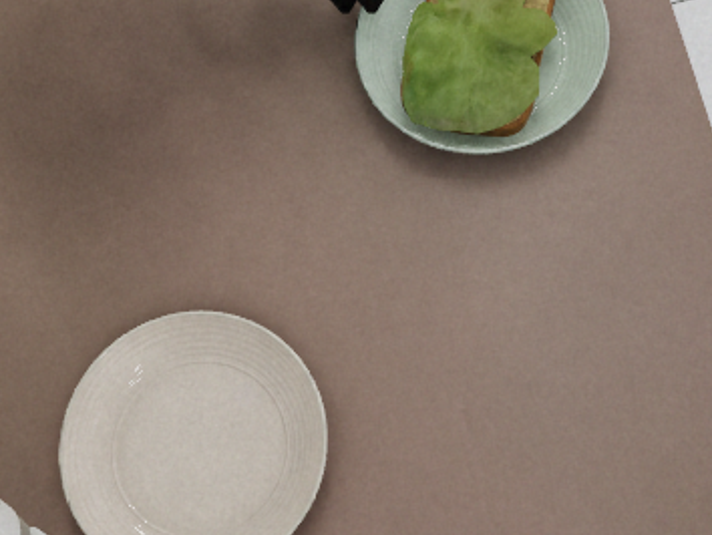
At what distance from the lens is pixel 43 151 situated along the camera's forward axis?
962 mm

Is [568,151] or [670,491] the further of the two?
[568,151]

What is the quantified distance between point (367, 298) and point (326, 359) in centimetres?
5.6

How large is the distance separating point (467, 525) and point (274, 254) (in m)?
0.26

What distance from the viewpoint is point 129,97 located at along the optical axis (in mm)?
968

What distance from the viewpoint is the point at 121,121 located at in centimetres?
96.2

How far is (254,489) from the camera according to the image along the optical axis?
33.46 inches

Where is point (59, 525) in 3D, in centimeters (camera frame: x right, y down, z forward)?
(-22.2, 19.3, 86.2)

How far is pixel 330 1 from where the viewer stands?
37.07 inches

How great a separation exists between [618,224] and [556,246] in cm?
5.0

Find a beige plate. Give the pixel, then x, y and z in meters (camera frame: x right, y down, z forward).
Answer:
(246,447), at (-0.082, 0.134, 0.860)

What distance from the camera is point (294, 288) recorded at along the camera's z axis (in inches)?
35.43

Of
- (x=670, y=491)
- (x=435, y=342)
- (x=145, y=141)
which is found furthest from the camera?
(x=145, y=141)

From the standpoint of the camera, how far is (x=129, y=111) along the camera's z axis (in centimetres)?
96.4

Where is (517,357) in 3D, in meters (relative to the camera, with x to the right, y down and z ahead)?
(0.121, 0.067, 0.864)

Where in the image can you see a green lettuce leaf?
(445,53)

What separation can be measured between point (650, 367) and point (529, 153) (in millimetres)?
191

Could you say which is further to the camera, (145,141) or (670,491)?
(145,141)

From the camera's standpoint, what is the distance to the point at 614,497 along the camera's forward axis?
0.82 metres
